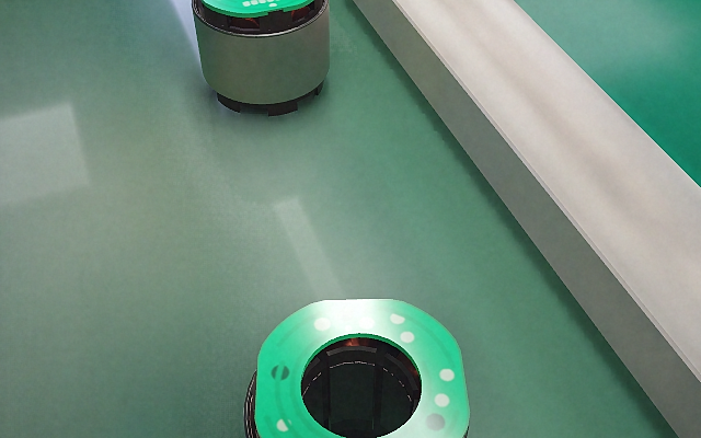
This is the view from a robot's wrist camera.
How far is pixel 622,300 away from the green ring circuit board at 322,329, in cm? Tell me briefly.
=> Just about 8 centimeters.
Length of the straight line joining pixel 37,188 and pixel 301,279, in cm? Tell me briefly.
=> The distance is about 9 centimeters.
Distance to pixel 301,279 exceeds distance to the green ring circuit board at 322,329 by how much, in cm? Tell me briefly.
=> My estimate is 6 centimeters.
